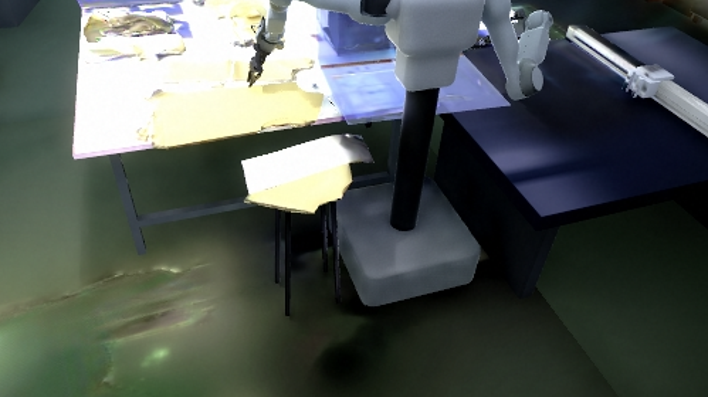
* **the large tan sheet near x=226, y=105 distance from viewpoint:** 2.34m
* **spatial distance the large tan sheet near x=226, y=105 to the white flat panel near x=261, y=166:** 0.34m
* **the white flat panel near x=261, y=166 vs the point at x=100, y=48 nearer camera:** the white flat panel near x=261, y=166
